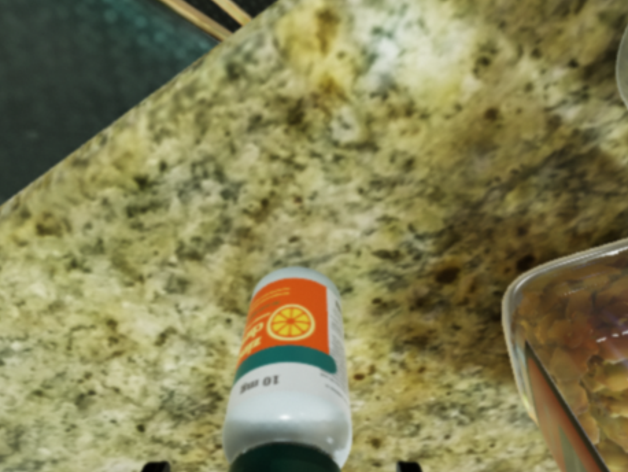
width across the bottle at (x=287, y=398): 4.6 cm
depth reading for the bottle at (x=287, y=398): 13.3 cm
